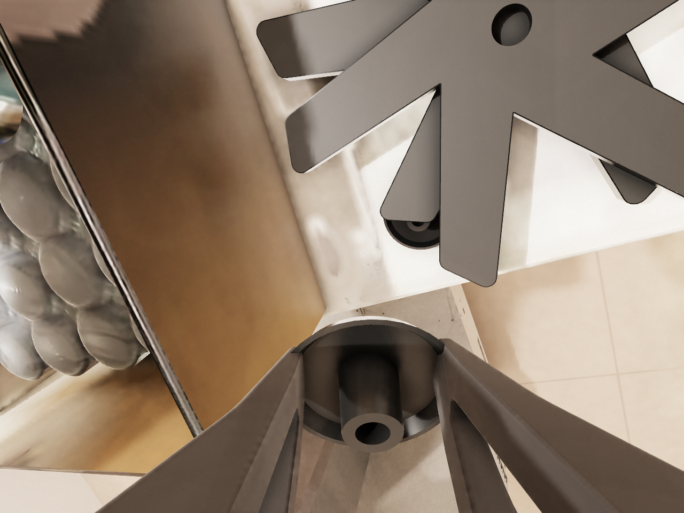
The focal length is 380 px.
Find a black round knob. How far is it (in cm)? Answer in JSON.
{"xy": [395, 396], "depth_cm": 8.8}
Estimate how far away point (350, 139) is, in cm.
20.1
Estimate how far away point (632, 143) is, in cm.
16.8
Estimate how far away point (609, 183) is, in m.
0.189
